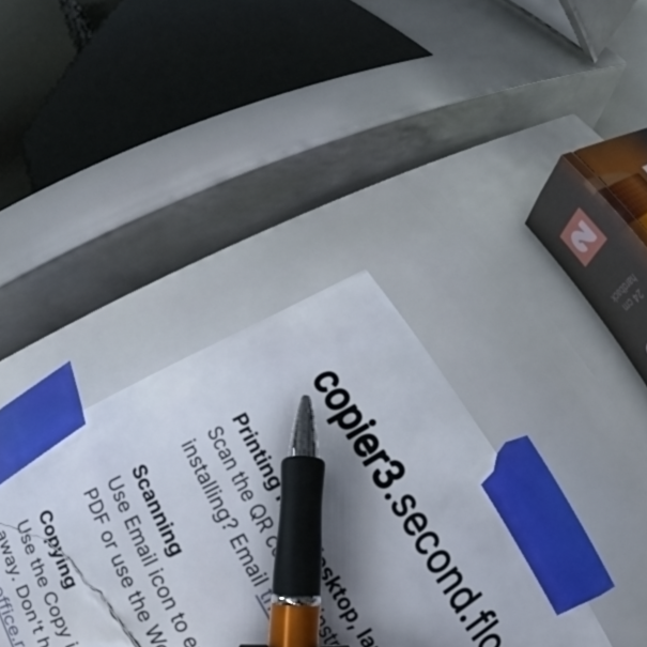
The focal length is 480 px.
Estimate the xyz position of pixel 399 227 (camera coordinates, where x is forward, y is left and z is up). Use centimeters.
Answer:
(18.6, -3.0, 3.8)

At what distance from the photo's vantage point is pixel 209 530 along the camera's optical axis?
0.128 m

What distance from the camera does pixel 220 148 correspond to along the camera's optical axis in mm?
179

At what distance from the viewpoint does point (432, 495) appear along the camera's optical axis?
137 mm

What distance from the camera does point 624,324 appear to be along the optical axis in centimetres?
16.1

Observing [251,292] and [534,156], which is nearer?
[251,292]

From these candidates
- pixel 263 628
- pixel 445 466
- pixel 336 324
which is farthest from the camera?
pixel 336 324

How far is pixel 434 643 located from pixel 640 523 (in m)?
0.085

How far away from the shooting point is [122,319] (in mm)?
158

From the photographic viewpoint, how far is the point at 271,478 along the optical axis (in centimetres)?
13.7

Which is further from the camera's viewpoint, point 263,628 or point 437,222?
point 437,222

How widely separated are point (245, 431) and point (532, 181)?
0.559ft

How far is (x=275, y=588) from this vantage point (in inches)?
4.04

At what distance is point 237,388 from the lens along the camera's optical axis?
149 millimetres

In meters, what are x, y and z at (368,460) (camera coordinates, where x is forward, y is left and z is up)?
(0.142, -0.014, -0.041)

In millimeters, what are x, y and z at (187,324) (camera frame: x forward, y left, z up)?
(159, 46, 0)

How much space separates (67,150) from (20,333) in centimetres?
8.0

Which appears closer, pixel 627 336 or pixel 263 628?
pixel 263 628

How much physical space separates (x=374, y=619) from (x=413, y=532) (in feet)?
0.093

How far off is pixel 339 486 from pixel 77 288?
12.2 cm

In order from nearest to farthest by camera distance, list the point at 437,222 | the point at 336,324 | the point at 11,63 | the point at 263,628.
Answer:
the point at 263,628, the point at 336,324, the point at 437,222, the point at 11,63

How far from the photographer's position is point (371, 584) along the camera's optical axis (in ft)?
0.406

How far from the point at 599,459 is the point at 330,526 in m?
0.096
